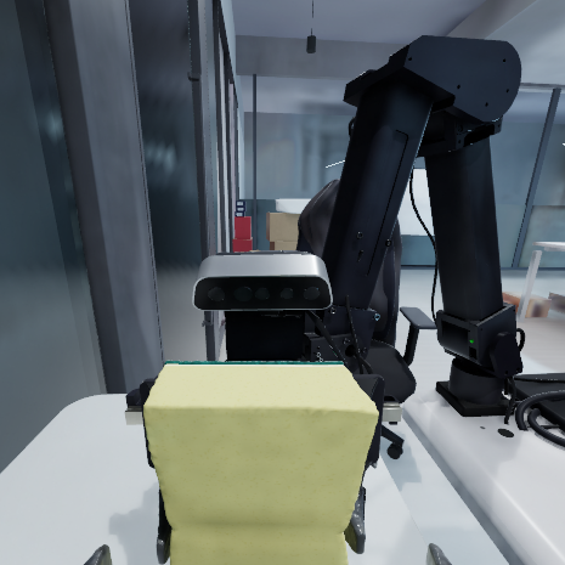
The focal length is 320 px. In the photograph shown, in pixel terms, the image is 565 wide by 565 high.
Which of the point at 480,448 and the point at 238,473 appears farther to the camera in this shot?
the point at 480,448

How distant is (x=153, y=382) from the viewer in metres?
0.172

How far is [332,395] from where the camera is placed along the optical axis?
0.098 metres

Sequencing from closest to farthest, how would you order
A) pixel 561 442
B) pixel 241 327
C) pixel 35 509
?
pixel 241 327 < pixel 35 509 < pixel 561 442

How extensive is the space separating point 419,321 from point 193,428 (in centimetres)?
120.2

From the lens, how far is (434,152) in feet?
1.059

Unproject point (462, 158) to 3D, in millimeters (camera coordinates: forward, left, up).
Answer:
(310, -164, 108)

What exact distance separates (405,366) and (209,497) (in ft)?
4.232

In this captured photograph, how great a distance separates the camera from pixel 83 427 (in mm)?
422

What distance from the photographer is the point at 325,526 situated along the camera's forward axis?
101 mm

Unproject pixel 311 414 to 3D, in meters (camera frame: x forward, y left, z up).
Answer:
(0.092, -0.009, -0.041)

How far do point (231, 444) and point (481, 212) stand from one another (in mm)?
347

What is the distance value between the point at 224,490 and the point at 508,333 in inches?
14.82

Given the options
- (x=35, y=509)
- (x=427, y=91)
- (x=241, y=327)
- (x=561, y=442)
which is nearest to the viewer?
(x=241, y=327)

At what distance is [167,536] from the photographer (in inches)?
4.31

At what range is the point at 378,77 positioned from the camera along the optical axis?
27.6 centimetres

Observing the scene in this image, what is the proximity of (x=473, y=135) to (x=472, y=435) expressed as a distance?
32.4 centimetres

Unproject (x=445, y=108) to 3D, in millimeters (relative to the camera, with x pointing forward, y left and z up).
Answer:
(280, -132, 136)

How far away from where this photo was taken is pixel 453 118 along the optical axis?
0.290 metres

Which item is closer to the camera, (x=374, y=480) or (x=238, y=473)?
(x=238, y=473)

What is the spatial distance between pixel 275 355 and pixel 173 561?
0.118 m

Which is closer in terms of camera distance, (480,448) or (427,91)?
(427,91)

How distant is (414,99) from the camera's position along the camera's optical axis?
10.90 inches
